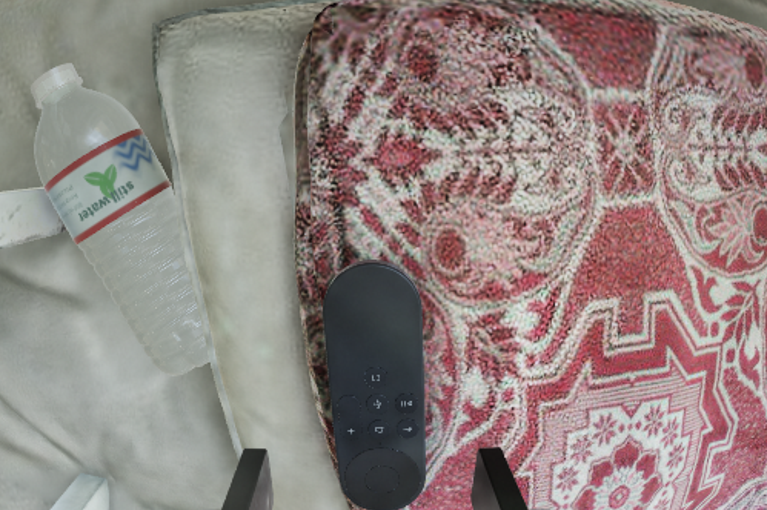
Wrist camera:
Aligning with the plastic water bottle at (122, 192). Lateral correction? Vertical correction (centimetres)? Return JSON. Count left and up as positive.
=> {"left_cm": 12.8, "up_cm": 7.6}
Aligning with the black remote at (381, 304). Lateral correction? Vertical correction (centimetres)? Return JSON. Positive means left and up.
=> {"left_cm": -0.4, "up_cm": 3.5}
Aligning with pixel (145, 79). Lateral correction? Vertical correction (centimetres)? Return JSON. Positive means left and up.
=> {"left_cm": 14.1, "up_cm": 14.5}
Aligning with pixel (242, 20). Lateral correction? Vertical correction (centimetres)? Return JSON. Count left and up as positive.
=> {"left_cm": 6.3, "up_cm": 16.0}
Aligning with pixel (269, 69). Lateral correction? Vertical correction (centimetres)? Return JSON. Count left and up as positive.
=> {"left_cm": 4.6, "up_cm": 13.1}
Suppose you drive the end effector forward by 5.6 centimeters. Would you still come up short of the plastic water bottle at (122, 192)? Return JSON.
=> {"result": true}
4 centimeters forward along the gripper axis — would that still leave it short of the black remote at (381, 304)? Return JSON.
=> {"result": true}
